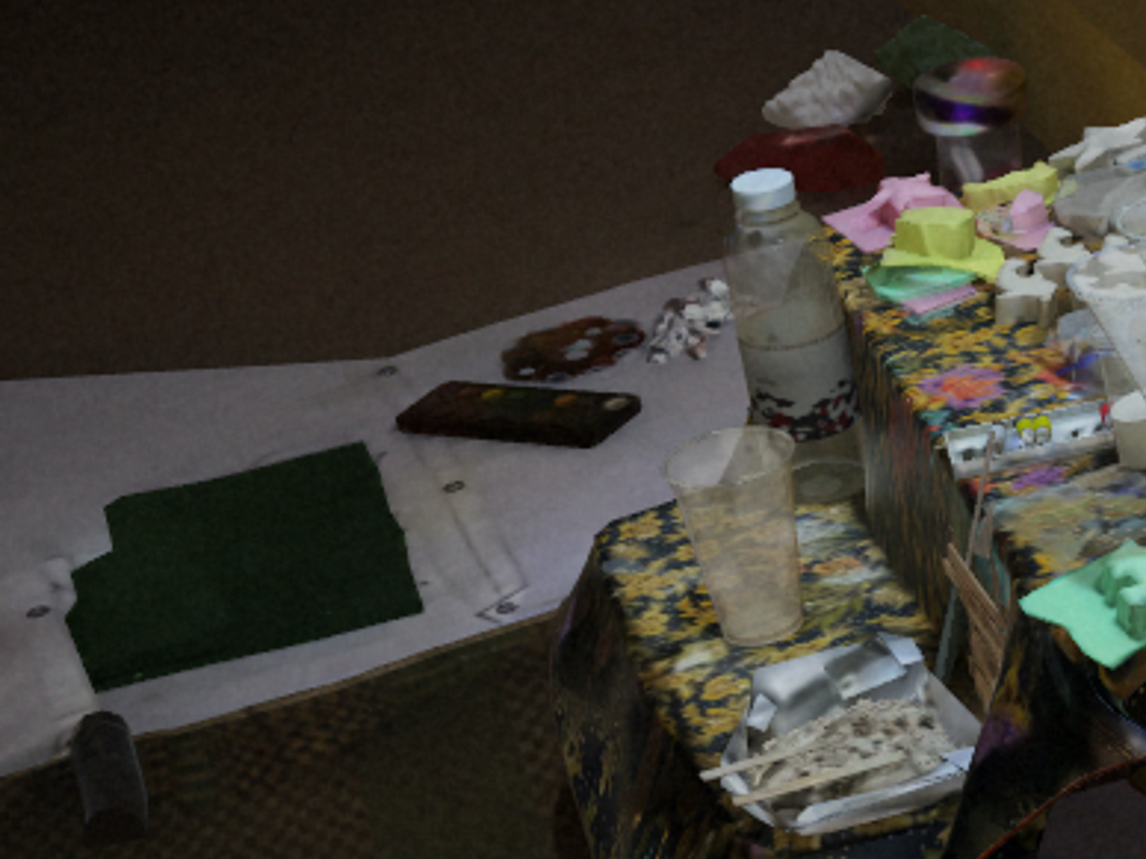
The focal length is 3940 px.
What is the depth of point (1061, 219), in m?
2.58
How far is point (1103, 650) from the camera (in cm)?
204.2
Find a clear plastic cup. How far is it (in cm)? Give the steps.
Location: (739, 544)
Edge pixels: (725, 428), (736, 643)
Span in the image = √((736 − 725)² + (643 − 428)²) = 215 px
Physical span ≈ 13.1 cm
Distance from the camera = focal length × physical span / span in the image = 3940 × 13.1 / 215 = 240.1 cm
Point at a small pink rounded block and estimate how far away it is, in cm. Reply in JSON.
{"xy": [1005, 222], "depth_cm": 260.9}
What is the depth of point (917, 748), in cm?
218.8
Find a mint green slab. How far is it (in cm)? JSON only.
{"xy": [1112, 606], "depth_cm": 208.4}
